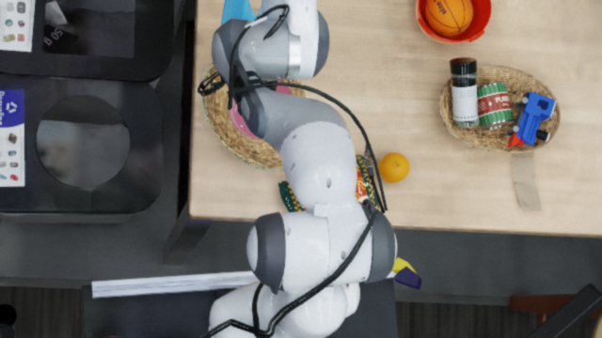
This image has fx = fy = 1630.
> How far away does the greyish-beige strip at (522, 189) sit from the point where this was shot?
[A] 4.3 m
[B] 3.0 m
[B]
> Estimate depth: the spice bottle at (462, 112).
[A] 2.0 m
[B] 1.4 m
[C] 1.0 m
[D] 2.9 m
[D]
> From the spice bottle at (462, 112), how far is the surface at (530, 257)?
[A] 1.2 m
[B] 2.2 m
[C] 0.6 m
[A]
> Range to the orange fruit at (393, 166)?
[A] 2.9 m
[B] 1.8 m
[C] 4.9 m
[A]
